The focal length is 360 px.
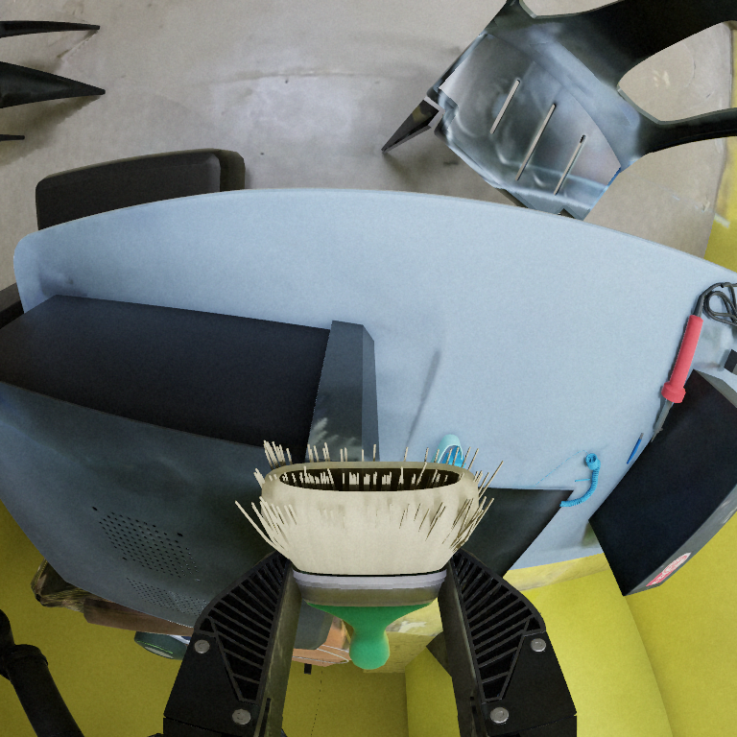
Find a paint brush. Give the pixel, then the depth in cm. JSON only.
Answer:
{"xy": [380, 523], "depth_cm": 8.1}

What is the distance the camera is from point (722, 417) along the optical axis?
11.09 inches

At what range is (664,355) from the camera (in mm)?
331

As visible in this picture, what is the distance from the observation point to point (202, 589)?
0.807 feet

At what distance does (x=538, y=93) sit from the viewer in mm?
390

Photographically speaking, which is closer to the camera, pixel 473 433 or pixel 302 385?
pixel 302 385

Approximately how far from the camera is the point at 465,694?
0.067m

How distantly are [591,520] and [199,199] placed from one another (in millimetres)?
675

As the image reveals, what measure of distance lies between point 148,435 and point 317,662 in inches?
51.46

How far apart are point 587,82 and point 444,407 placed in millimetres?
532

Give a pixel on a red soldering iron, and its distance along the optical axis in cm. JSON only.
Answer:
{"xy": [688, 344], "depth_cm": 30.4}

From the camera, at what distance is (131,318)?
0.270 meters

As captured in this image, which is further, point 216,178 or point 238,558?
point 216,178

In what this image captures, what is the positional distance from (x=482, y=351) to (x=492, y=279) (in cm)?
7.0

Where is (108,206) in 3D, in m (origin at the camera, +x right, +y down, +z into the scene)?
(-0.594, -0.370, 0.618)

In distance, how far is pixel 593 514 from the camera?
0.475 m

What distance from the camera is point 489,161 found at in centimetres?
45.7

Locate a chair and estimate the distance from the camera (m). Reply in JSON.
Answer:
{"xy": [593, 111], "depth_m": 0.387}

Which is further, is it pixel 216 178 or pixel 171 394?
pixel 216 178

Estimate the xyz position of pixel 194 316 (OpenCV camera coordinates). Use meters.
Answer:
(-0.155, -0.046, 0.293)
